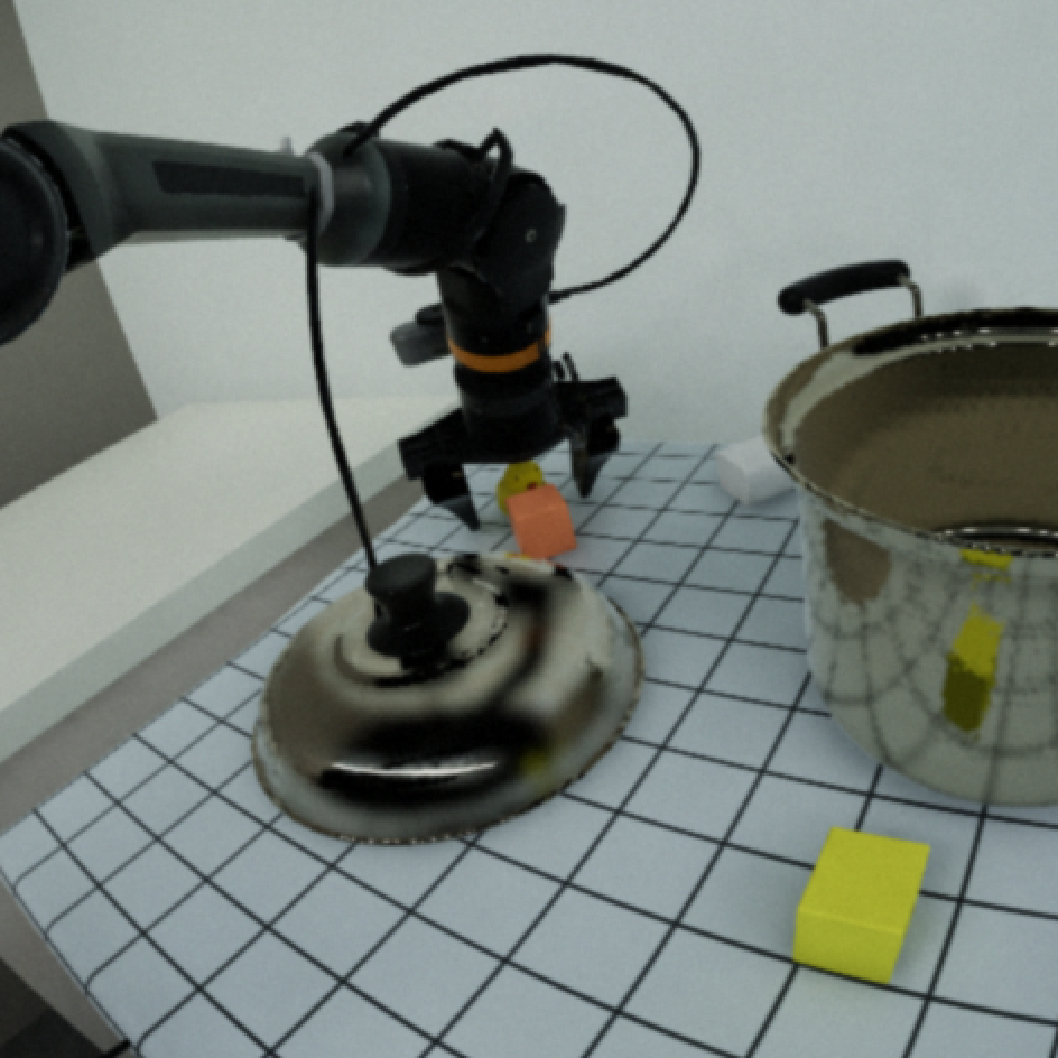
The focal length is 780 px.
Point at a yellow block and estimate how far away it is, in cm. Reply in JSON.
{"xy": [848, 873], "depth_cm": 18.9}
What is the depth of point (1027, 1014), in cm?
14.2
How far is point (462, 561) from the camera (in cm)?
43.2
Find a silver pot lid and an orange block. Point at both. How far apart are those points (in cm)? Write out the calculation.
Silver pot lid: pixel (532, 687), depth ≈ 32.1 cm
Orange block: pixel (554, 534), depth ≈ 47.6 cm
Offset in the image plane ≈ 6.4 cm
Depth offset = 47.6 − 32.1 = 15.5 cm
Total distance = √(offset in the image plane² + depth offset²) = √(6.4² + 15.5²) = 16.8 cm
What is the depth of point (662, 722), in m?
0.323
